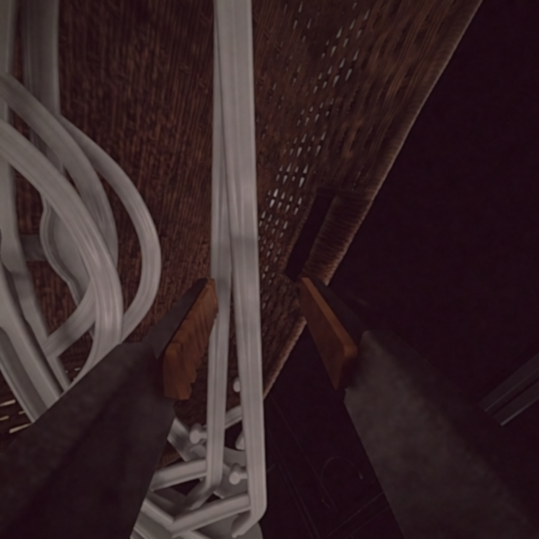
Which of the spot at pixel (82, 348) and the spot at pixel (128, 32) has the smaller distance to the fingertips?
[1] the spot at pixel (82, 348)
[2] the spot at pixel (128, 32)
2
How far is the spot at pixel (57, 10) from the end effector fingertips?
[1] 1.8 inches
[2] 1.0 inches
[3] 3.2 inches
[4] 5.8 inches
4
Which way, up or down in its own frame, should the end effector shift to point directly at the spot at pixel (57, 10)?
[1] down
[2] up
2
